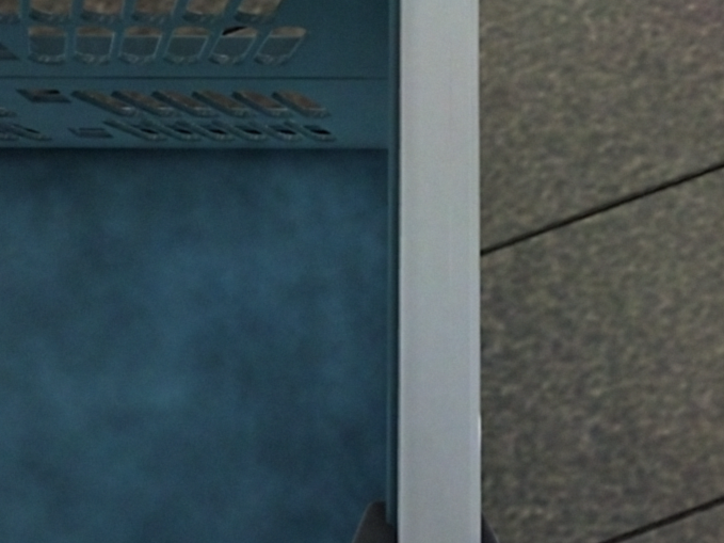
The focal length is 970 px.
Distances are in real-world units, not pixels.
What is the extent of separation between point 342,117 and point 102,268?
0.268 feet

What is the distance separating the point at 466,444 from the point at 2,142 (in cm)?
19.3

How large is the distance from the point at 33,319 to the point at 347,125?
0.101m

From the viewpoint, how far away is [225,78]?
0.204 meters

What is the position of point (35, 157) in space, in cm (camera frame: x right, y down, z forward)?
(-9.0, -3.1, 27.0)

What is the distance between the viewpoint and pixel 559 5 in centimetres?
27.3

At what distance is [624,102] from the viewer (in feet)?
0.885

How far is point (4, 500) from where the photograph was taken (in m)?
0.260

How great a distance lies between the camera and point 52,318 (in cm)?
26.4

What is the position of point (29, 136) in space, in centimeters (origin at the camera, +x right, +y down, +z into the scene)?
(-8.8, -3.6, 25.8)

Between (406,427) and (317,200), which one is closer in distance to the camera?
(406,427)

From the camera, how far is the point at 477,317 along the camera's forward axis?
115 millimetres

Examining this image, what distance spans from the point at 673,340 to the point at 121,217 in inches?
6.11

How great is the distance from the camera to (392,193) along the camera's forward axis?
126 mm

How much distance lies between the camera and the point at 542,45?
272mm

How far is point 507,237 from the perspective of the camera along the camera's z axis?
0.876 feet

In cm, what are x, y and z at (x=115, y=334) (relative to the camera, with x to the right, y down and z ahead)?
(-6.6, 1.7, 26.3)

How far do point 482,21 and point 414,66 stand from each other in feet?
0.538

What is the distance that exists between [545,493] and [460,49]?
16.9cm

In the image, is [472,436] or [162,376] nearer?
[472,436]

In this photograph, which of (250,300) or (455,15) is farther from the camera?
(250,300)
